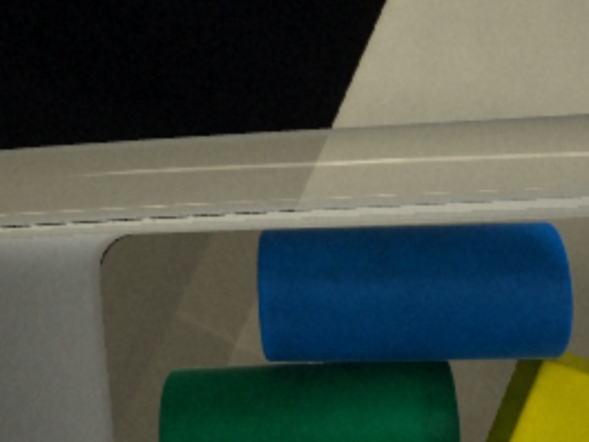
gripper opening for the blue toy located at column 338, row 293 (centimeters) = 2.8
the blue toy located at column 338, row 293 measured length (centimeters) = 6.1
